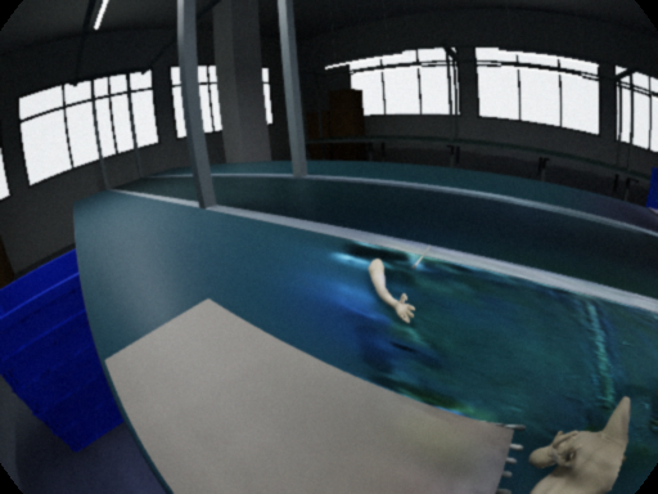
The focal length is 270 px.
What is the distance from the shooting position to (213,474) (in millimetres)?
113

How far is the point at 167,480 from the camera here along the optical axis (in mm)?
103

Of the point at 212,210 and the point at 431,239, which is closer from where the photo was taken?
the point at 431,239

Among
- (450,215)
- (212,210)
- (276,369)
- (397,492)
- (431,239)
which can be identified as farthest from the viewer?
(212,210)

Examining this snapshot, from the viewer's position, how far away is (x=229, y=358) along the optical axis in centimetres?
20.8

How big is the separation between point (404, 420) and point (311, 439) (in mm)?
61

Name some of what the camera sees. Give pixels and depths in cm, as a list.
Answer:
- conveyor belt (607,273): 27.0 cm
- cream torso (537,459): 8.7 cm

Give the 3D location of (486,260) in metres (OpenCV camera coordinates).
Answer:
(0.223, 0.019, 0.339)

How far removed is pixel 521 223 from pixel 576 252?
151 millimetres

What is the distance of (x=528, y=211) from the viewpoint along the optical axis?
53.8 centimetres

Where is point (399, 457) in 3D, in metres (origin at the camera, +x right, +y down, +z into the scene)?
(0.041, 0.124, 0.123)

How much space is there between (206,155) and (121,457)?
3.649 ft

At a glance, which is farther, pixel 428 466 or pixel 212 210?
pixel 212 210

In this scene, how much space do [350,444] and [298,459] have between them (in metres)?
0.03

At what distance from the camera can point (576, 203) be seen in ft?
1.85

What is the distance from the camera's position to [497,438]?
0.12m

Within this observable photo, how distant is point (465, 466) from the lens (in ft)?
0.35

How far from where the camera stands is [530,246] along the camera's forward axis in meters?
0.38
